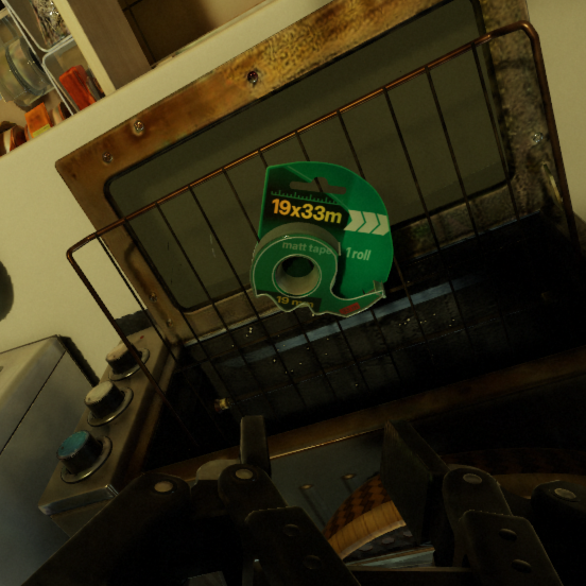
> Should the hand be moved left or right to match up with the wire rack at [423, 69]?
Right
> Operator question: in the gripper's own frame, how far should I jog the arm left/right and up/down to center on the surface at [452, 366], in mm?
184 millimeters to the right / 68 millimeters down
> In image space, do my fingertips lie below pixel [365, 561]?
No
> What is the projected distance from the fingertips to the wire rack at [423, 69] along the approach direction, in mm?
171 millimeters
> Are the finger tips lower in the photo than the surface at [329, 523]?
No
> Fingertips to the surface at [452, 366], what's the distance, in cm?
37 centimeters
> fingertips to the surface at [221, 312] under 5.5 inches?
No
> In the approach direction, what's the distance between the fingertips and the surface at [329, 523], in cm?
12 centimeters
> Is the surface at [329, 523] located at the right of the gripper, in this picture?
Yes
